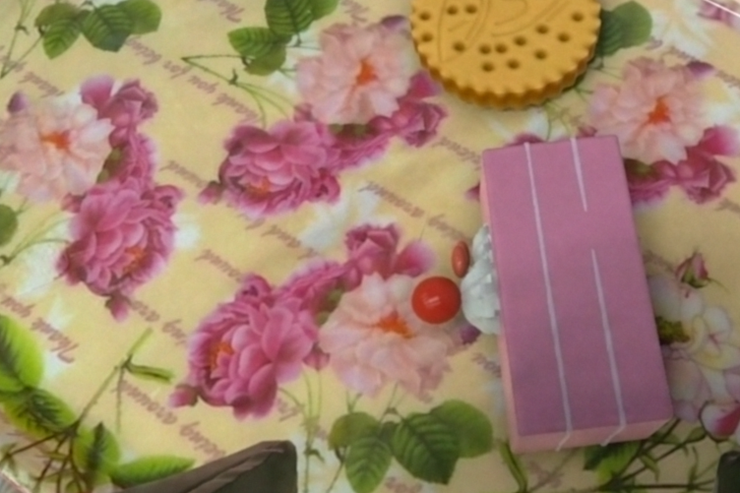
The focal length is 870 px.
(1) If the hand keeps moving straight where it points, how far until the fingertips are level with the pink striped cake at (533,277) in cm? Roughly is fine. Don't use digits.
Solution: five centimetres
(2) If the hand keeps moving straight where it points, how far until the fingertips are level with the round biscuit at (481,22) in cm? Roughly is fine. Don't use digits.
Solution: thirteen centimetres
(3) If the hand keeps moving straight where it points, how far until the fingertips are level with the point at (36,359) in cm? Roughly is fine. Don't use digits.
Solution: six centimetres
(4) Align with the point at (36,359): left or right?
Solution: left
